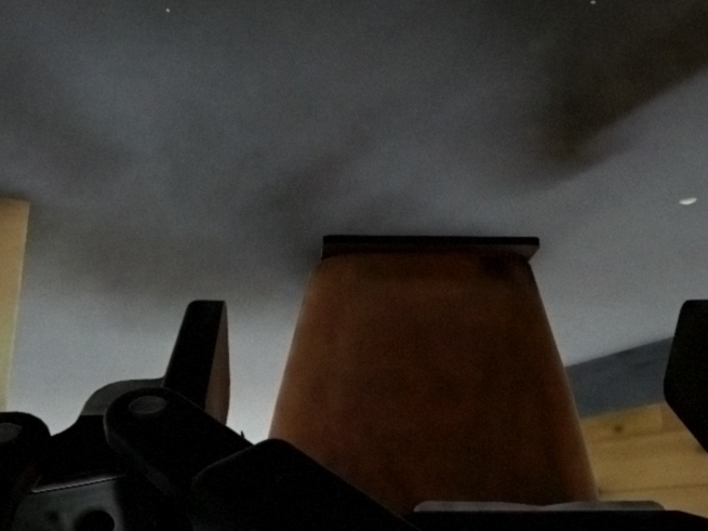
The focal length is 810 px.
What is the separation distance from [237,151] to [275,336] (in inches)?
5.63

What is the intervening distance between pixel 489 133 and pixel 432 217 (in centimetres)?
4.0

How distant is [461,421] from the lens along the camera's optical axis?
0.182 m

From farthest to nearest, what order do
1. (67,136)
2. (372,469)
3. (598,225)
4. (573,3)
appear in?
(598,225), (372,469), (67,136), (573,3)

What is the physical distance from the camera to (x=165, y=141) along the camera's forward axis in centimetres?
15.4

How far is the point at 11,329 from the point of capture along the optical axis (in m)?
0.166

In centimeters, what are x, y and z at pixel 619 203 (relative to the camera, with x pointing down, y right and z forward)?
(-1.3, 5.8, 18.7)

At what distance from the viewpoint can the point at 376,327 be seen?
0.194 m

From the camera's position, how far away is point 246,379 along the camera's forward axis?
1.196 feet

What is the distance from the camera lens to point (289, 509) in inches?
3.24

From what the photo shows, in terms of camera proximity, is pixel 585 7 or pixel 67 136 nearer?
pixel 585 7

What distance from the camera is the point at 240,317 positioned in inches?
10.59

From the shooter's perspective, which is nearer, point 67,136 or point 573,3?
point 573,3

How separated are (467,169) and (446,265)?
0.040 m

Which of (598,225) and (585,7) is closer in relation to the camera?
(585,7)

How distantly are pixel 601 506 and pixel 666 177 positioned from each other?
0.315ft

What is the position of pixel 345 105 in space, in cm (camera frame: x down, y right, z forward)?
(-2.8, -0.2, 14.4)

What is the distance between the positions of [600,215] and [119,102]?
111 mm

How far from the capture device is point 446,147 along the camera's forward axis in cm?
16.0

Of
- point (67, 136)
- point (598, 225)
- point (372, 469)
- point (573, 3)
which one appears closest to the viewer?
point (573, 3)

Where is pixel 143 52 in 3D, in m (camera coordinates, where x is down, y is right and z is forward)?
(-0.033, -0.033, 0.127)

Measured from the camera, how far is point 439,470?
0.175 m

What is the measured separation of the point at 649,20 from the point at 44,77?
9.4 centimetres
